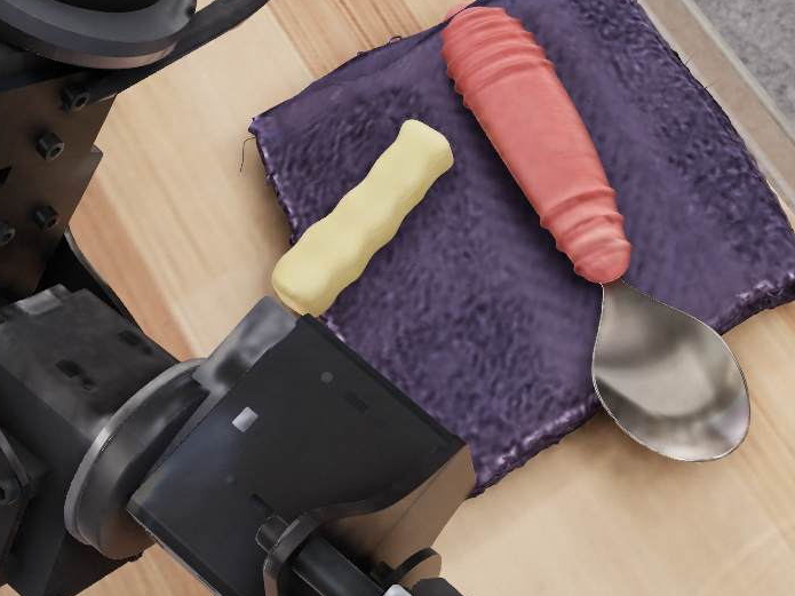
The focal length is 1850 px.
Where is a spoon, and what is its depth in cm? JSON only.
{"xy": [668, 372], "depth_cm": 41.8}
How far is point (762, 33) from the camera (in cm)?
117.3
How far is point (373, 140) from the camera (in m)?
0.446
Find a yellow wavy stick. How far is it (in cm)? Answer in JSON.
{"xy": [297, 278], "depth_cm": 42.3}
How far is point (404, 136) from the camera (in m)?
0.438
